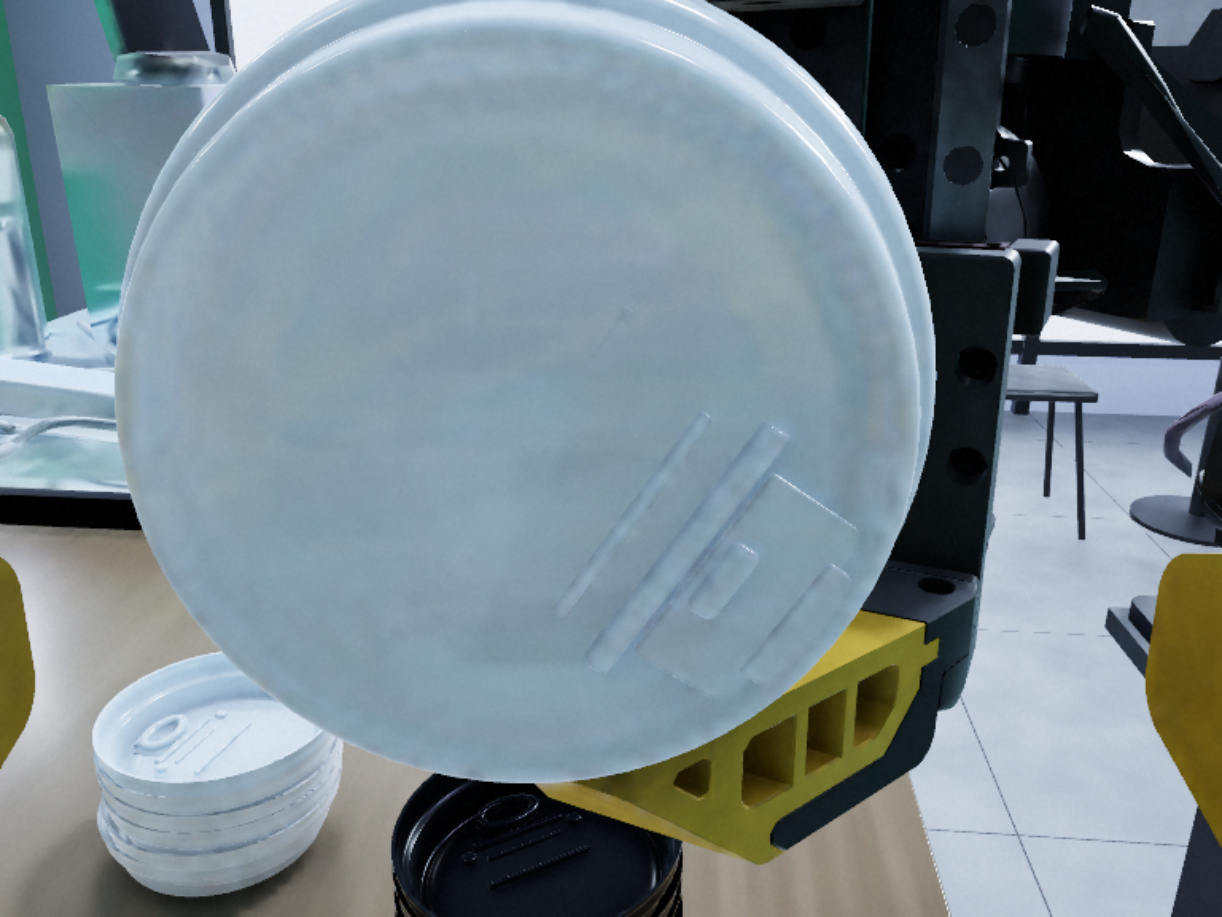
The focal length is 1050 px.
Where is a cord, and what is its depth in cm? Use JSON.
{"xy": [108, 425], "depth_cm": 68.0}
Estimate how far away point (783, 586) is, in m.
0.10
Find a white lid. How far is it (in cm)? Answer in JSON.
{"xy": [522, 252], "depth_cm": 8.7}
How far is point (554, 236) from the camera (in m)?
0.09
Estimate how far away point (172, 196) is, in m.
0.09
